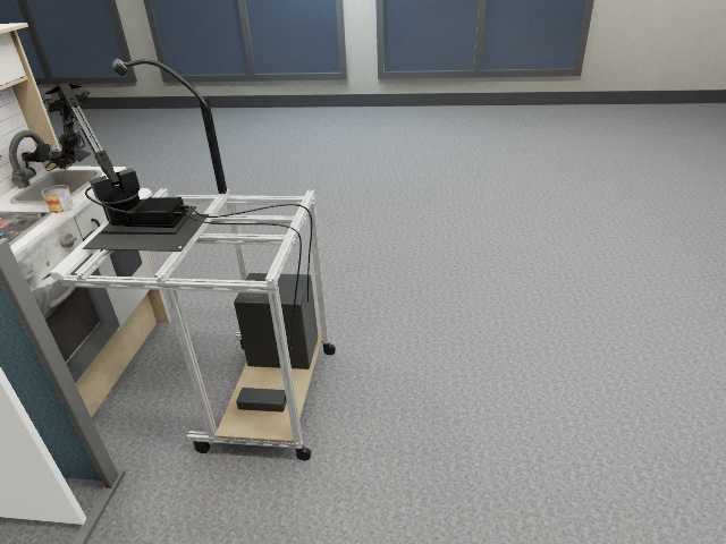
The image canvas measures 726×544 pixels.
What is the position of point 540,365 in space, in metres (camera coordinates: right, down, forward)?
(0.598, 0.315, 1.785)

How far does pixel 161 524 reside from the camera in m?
1.364

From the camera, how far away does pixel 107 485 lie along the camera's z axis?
4.698 ft

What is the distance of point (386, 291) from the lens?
2.177 meters

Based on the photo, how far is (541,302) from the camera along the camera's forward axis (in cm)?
207.6

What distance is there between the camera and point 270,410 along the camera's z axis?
60.79 inches

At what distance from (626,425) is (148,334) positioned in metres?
1.664

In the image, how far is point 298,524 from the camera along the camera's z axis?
1.348 m

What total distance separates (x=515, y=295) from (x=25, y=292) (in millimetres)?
1661

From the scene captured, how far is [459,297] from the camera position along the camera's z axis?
2.123 m

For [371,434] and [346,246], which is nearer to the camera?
[371,434]

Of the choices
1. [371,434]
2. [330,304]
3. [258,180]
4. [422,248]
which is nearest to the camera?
[371,434]

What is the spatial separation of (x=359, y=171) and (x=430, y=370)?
68.86 inches

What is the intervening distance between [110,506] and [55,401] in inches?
13.22

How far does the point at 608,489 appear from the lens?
139.3 cm

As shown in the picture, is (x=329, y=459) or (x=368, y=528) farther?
(x=329, y=459)

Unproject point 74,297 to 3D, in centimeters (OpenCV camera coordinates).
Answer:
(-81.5, 7.2, 149.6)
